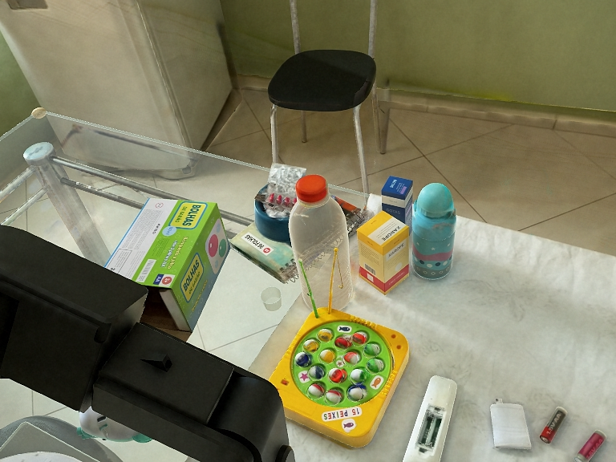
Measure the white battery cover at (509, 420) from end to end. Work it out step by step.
Physical size ≈ 5.7 cm
Edge pixels: (508, 403), (513, 448)
Size in pixels = sqrt((513 - 508)^2 + (448 - 403)^2) = 45 px
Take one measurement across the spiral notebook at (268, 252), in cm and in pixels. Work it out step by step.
Physical size ≈ 5.4 cm
Edge pixels: (259, 267), (276, 241)
Size in pixels = sqrt((276 - 259)^2 + (267 - 241)^2) = 31 px
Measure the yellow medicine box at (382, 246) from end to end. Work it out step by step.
Physical size ≈ 13.4 cm
Edge pixels: (382, 211), (382, 294)
Size in pixels = 294 - 211 = 83 px
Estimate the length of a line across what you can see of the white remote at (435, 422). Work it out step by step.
Physical size ≈ 4.0 cm
Edge pixels: (417, 417), (448, 427)
Size in pixels = sqrt((448 - 417)^2 + (427 - 417)^2) = 33 px
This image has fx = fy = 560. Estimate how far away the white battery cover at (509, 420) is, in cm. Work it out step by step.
Distance = focal length * physical size / size in pixels = 560 * 5.7 / 45 = 70.9 cm
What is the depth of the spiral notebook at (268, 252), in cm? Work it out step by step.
Distance = focal length * physical size / size in pixels = 560 * 5.4 / 31 = 97.5 cm
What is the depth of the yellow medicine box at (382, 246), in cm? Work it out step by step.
Distance = focal length * physical size / size in pixels = 560 * 13.4 / 83 = 90.4 cm
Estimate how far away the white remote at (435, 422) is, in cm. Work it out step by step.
Distance = focal length * physical size / size in pixels = 560 * 4.0 / 33 = 67.9 cm
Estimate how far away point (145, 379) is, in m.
0.480
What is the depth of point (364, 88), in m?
1.947
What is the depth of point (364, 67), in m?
2.037
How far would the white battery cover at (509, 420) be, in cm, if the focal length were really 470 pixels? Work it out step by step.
Distance = focal length * physical size / size in pixels = 470 * 5.7 / 45 = 59.5 cm
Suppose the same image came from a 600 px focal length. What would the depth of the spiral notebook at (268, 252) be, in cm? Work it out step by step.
Distance = focal length * physical size / size in pixels = 600 * 5.4 / 31 = 104.5 cm
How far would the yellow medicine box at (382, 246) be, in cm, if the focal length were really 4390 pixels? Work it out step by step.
Distance = focal length * physical size / size in pixels = 4390 * 13.4 / 83 = 708.7 cm
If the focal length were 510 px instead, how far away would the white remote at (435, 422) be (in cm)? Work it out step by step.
Distance = focal length * physical size / size in pixels = 510 * 4.0 / 33 = 61.8 cm
